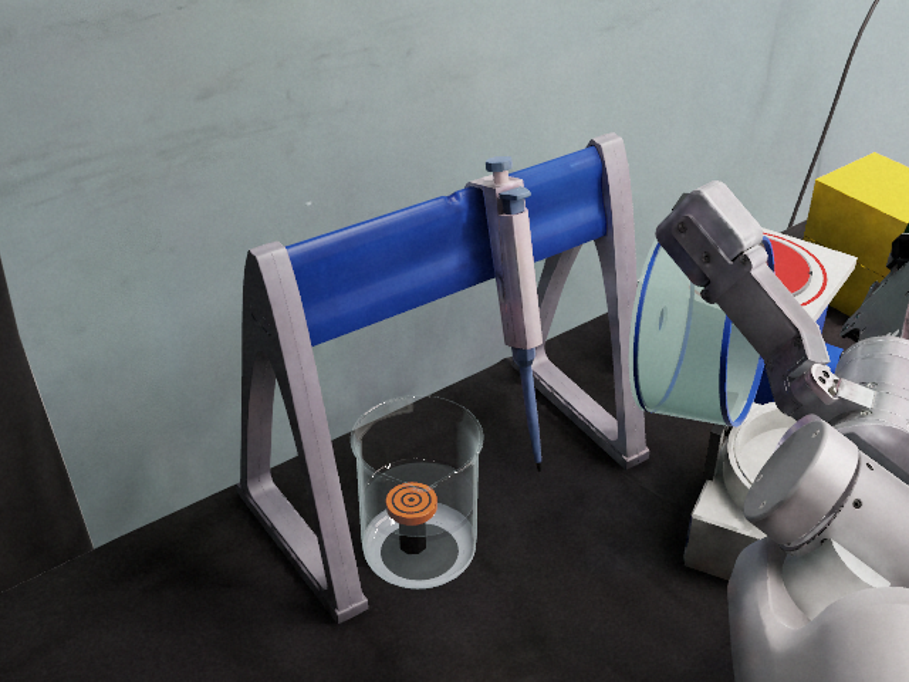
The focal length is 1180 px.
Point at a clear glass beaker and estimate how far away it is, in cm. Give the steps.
Pixel: (415, 537)
Opposite edges: (416, 394), (416, 587)
Span in the image = 587 - 394 = 193 px
Physical span ≈ 14.2 cm
Depth = focal length × physical span / span in the image = 1180 × 14.2 / 193 = 86.8 cm
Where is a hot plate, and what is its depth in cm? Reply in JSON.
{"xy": [833, 277], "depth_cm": 106.0}
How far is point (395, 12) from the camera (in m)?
1.19
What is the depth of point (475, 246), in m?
0.84
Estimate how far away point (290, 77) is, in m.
1.15
